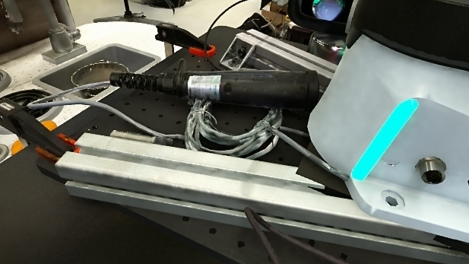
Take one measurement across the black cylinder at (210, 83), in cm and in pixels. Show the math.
Physical size ≈ 24.8 cm
Edges: (110, 75), (319, 92)
Size in pixels = √((319 − 110)² + (92 − 75)²) = 210 px
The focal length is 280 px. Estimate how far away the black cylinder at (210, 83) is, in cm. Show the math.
Depth = focal length × physical size / size in pixels = 280 × 24.8 / 210 = 33.1 cm
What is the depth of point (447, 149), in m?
0.18
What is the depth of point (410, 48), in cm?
16.5
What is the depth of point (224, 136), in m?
0.27
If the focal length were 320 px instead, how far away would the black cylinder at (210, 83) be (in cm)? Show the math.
Depth = focal length × physical size / size in pixels = 320 × 24.8 / 210 = 37.8 cm
